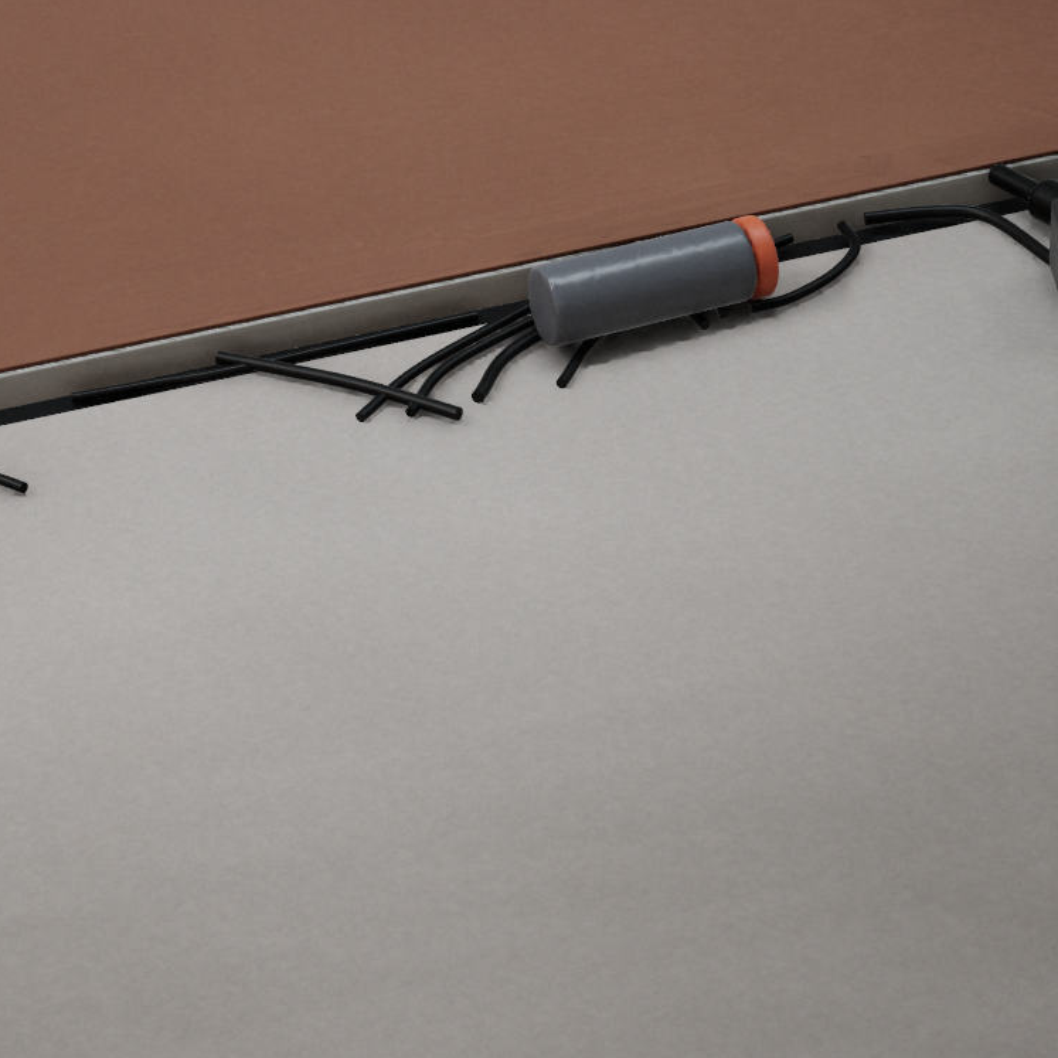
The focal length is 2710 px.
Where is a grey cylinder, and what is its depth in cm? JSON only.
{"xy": [686, 261], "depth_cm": 100.6}
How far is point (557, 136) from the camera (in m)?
1.138
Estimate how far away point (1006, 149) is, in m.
1.087
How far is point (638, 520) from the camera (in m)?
0.919
